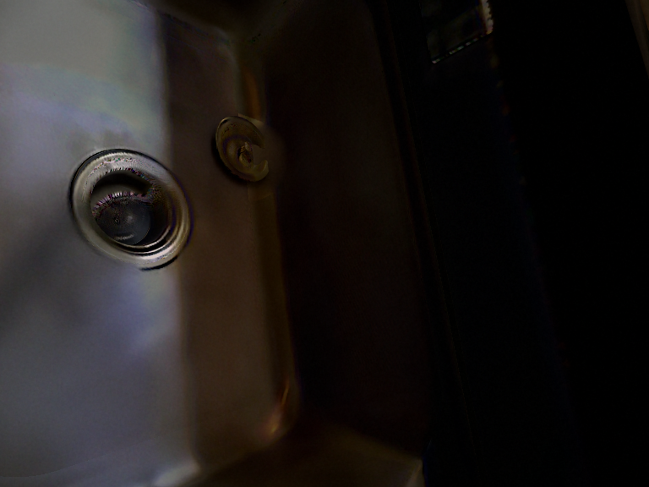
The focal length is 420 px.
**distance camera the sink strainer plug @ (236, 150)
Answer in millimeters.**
~487 mm.

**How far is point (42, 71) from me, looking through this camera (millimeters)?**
~348 mm.

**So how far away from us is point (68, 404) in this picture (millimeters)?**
~308 mm.

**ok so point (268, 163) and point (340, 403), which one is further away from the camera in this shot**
Point (268, 163).

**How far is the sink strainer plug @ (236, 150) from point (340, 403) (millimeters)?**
~304 mm.

